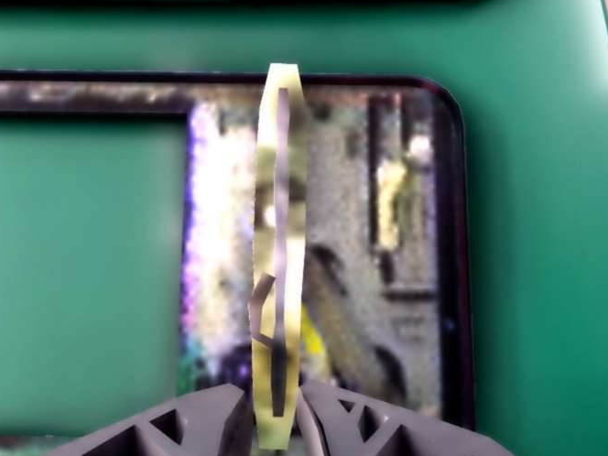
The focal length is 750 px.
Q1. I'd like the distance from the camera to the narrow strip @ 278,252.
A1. 0.126 meters

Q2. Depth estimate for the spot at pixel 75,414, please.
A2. 0.146 meters

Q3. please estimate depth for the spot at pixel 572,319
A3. 0.152 meters

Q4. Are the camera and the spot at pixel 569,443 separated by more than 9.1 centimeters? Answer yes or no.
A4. yes

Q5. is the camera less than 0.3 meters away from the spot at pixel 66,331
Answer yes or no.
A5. yes

